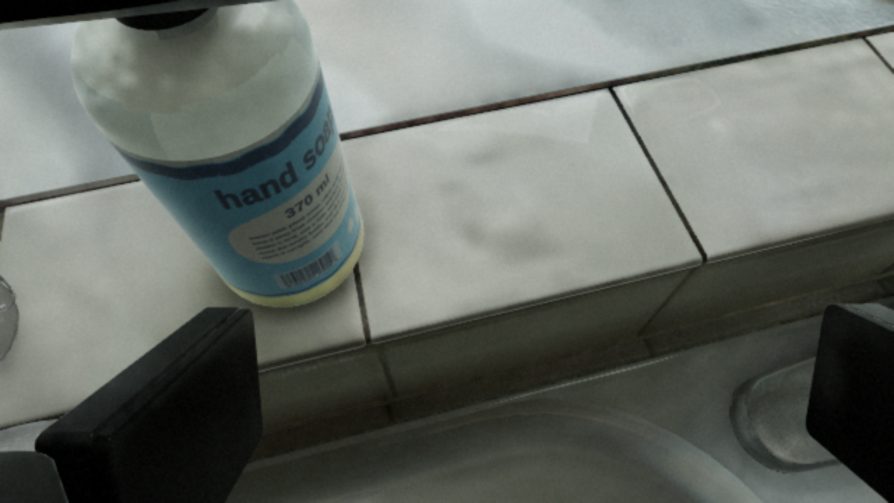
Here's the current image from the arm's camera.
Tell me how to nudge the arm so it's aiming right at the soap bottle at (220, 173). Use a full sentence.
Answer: The horizontal and vertical correction to target the soap bottle at (220, 173) is 78 mm to the left and 24 mm up.
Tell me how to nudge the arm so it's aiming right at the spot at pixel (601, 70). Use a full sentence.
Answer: The horizontal and vertical correction to target the spot at pixel (601, 70) is 69 mm to the right and 68 mm up.
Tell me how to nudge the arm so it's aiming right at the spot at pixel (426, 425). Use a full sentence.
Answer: The horizontal and vertical correction to target the spot at pixel (426, 425) is 26 mm to the left and 121 mm down.
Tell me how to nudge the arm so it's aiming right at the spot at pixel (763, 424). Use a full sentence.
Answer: The horizontal and vertical correction to target the spot at pixel (763, 424) is 149 mm to the right and 113 mm down.
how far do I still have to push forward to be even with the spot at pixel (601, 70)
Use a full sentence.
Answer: The fingertips would draw level with the spot at pixel (601, 70) after a forward move of 224 mm.
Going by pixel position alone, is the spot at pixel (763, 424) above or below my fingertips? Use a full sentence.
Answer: The spot at pixel (763, 424) appears below the fingertips in the picture.
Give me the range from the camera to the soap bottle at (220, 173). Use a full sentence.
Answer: Measured from the camera, the soap bottle at (220, 173) is 154 mm away.
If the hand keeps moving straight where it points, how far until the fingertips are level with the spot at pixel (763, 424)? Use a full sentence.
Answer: The along-axis distance from the fingertips to the spot at pixel (763, 424) works out to 170 mm.
